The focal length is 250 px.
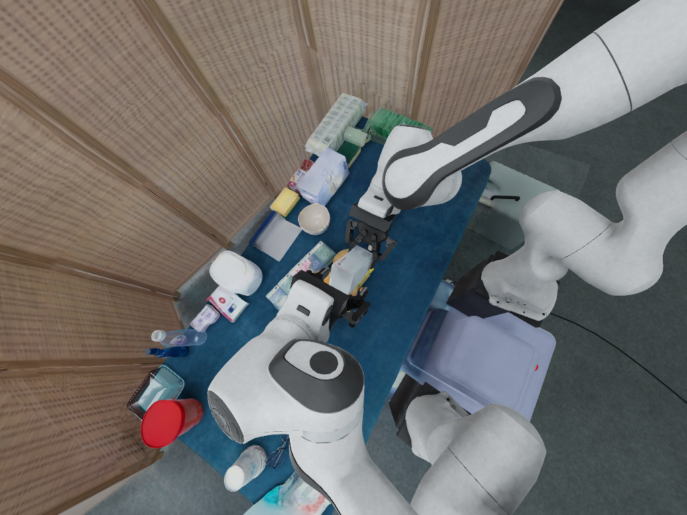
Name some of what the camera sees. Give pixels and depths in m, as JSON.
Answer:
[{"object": "pale purple small pack", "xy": [208, 318], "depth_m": 0.878}, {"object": "lavender tissue pack", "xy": [337, 170], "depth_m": 0.976}, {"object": "white rounded container", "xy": [228, 275], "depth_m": 0.824}, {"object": "large pale green pack", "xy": [327, 135], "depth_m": 1.038}, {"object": "white box", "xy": [349, 276], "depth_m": 0.573}, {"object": "beige bowl", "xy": [309, 222], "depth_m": 0.975}]

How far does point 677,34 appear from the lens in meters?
0.256

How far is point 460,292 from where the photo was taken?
100.3 centimetres

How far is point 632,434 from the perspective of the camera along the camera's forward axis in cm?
127.2

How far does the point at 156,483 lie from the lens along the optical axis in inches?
55.44

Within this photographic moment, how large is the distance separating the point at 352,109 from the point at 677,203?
998 mm

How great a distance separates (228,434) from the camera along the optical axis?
283 mm

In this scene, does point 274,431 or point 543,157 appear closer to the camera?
point 274,431

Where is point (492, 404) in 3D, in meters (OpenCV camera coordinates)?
(0.263, 0.260, 0.448)

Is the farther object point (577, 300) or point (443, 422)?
point (577, 300)

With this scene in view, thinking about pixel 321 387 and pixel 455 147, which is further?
pixel 455 147

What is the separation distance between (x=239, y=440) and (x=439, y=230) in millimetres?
860

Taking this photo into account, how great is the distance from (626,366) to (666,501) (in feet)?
1.898

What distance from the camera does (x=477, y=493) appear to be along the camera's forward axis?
369mm

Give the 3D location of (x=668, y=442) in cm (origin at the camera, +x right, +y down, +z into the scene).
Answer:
(159.9, 91.3, 124.8)

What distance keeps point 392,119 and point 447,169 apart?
0.795 m

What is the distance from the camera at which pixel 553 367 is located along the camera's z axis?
1402mm

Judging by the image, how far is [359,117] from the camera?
1129 mm
